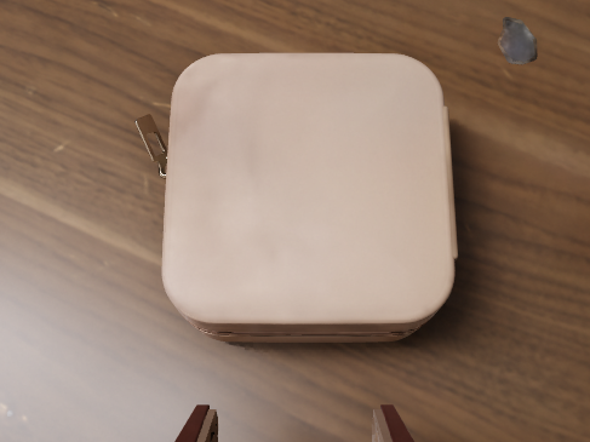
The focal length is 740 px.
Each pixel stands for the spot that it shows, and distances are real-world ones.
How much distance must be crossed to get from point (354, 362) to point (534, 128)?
0.411 ft

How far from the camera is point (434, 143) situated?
25.7 cm

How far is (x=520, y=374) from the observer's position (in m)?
0.283

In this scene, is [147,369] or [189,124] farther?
[147,369]

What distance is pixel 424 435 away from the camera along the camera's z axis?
276 millimetres

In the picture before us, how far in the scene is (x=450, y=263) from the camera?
244 mm

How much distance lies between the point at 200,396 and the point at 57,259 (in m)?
0.080

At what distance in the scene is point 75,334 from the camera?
0.288m

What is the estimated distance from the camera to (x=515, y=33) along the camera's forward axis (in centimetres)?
32.6

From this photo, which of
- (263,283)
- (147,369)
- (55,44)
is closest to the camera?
(263,283)

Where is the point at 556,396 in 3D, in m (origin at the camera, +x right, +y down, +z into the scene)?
(0.099, 0.066, 0.280)

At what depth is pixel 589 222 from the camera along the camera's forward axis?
0.301 m

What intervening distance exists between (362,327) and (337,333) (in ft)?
0.050

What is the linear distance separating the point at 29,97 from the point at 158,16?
0.066m

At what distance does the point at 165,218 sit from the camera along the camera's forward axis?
0.820 ft

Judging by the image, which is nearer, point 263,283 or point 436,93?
point 263,283

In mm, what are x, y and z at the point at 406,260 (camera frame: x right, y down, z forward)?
(36, 13, 243)
